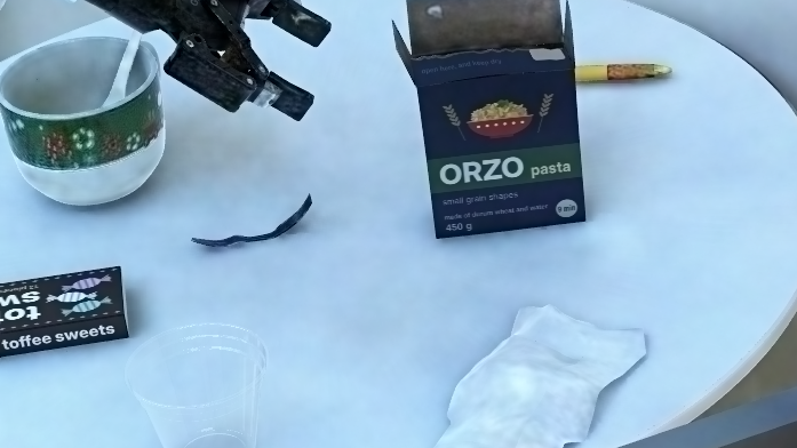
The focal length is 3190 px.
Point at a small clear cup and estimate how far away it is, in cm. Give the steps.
Pixel: (224, 365)
Edge pixels: (153, 428), (268, 362)
Apparent span = sqrt((268 - 153)^2 + (428 - 362)^2) = 133 px
Real span: about 8.6 cm
Depth = focal length * real span / apparent span = 3190 * 8.6 / 133 = 206.3 cm
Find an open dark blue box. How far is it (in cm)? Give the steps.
Pixel: (518, 126)
Edge pixels: (421, 119), (576, 101)
Apparent span = sqrt((576 - 421)^2 + (119 - 101)^2) = 156 px
Real span: about 10.9 cm
Depth = focal length * real span / apparent span = 3190 * 10.9 / 156 = 222.9 cm
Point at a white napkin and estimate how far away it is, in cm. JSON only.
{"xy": [500, 415], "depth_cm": 207.2}
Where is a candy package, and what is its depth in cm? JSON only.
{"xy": [44, 310], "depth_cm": 222.7}
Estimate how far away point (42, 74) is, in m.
2.41
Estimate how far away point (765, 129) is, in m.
2.36
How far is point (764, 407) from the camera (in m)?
1.36
